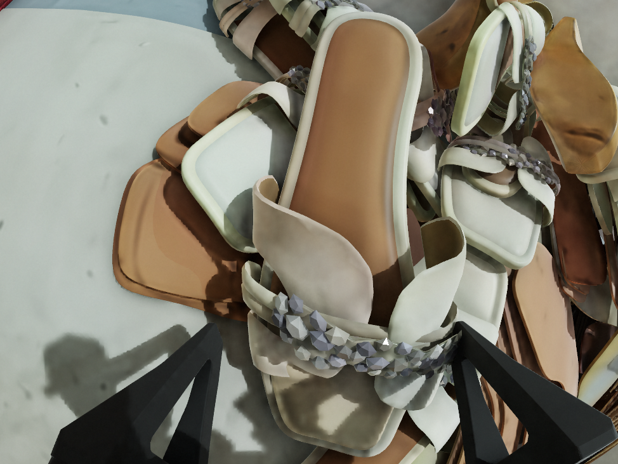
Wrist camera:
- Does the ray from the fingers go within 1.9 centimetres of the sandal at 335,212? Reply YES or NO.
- NO
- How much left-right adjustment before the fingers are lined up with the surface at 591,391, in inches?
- Close to 13.1 inches to the right.
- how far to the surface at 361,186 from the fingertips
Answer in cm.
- 6.6 centimetres.
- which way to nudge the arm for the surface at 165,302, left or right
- Hmm, left.
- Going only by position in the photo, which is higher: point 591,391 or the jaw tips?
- In the photo, the jaw tips appear higher than point 591,391.
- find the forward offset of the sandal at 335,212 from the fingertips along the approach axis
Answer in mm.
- It's 40 millimetres.
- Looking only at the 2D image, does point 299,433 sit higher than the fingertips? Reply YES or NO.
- NO.
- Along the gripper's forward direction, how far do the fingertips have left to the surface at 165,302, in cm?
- Roughly 2.7 centimetres.
